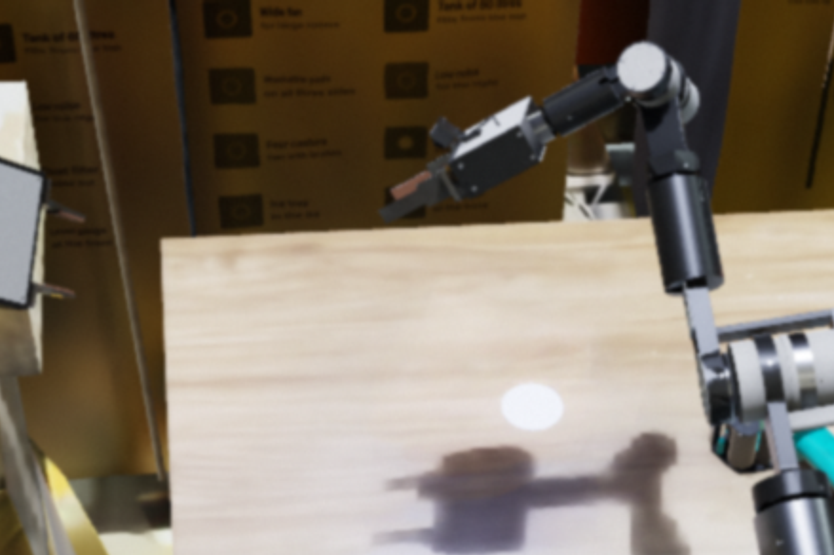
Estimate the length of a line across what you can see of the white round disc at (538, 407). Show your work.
Physical size ≈ 7.5 cm
Opposite edges: (502, 407), (562, 407)
Apparent size = 562 − 502 = 60 px
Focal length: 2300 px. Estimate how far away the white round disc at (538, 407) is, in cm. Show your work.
Distance from the camera = focal length × physical size ÷ apparent size = 2300 × 7.5 ÷ 60 = 287.5 cm
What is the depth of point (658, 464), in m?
2.83
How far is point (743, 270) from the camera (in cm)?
306.2
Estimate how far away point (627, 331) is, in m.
2.97
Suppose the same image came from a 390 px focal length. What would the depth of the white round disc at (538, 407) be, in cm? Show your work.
Distance from the camera = focal length × physical size ÷ apparent size = 390 × 7.5 ÷ 60 = 48.8 cm
